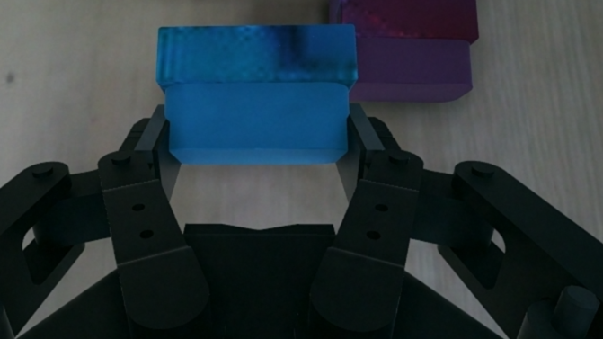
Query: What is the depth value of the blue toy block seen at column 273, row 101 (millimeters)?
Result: roughly 138 mm
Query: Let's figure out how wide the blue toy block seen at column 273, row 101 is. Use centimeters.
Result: roughly 5.8 cm
